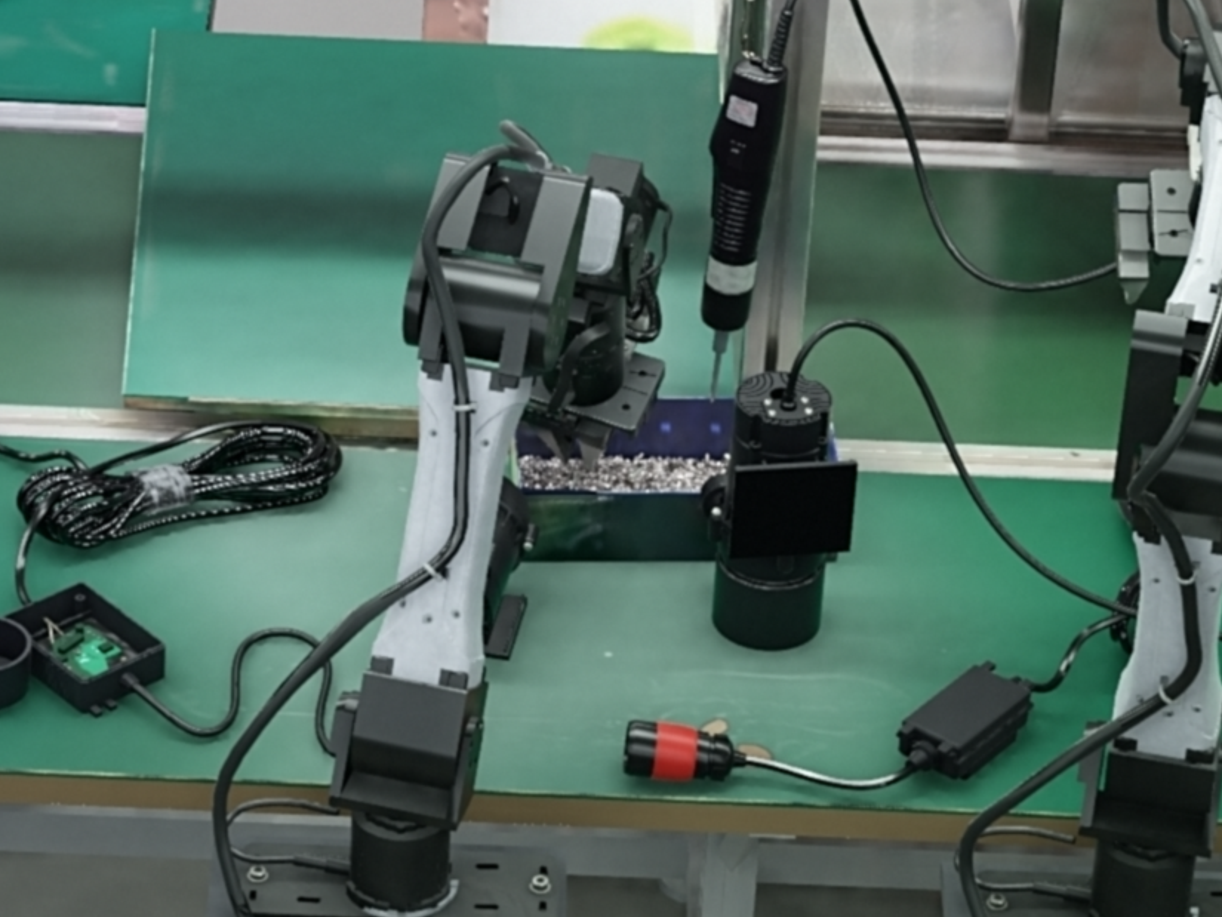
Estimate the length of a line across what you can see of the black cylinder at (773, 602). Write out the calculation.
Actual size ~ 7.4 cm
Edges: (712, 597), (821, 607)
Size in the image = sqrt((821 - 712)**2 + (607 - 597)**2) = 109 px
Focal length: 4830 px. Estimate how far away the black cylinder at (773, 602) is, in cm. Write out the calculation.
Distance = focal length * actual size / size in the image = 4830 * 7.4 / 109 = 327.9 cm
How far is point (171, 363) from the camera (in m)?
3.48
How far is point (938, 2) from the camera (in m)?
4.08
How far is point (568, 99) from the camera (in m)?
3.83
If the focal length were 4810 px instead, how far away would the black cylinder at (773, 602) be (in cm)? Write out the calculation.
Distance = focal length * actual size / size in the image = 4810 * 7.4 / 109 = 326.6 cm
